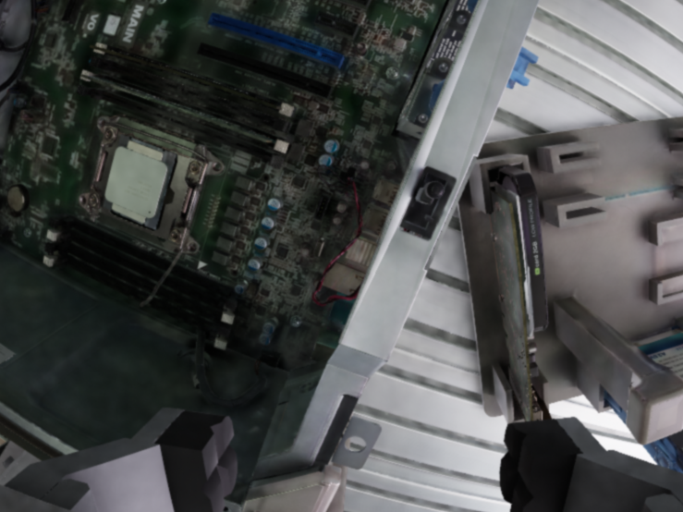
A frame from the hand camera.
Looking at the graphics card at 515,254 and the spot at 41,478, the camera sits closer to the spot at 41,478.
The spot at 384,426 appears at a camera distance of 13 inches.
The distance between the lens and the spot at 172,213 is 11 inches.
Checking the spot at 16,434 against the silver cpu at 132,157, the farther from the camera turns out to be the silver cpu at 132,157.
The spot at 464,396 sits 13 inches from the camera.
Going straight from the graphics card at 515,254 to the silver cpu at 132,157 covers 9 inches.
Looking through the camera, the spot at 523,110 is about 11 inches away.
Relative to the camera, the spot at 360,375 sits at a depth of 6 inches.
